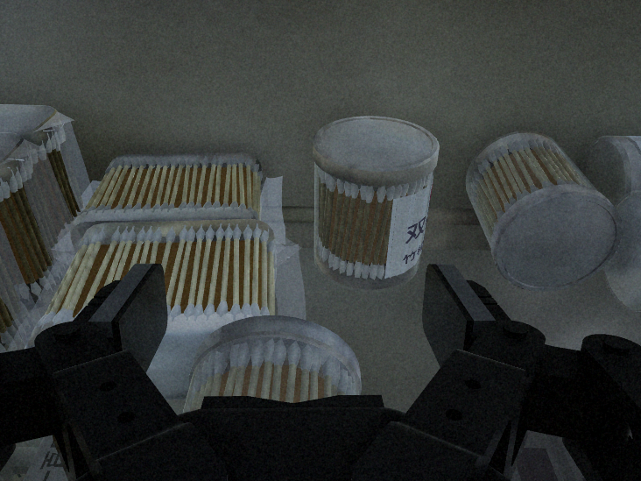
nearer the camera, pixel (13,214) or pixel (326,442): pixel (326,442)
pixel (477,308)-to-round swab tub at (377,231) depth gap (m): 0.118
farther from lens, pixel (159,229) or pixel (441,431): pixel (159,229)
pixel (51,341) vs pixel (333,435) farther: pixel (51,341)
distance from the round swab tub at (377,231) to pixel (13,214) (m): 0.160
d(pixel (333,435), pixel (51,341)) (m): 0.061
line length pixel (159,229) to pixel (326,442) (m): 0.182
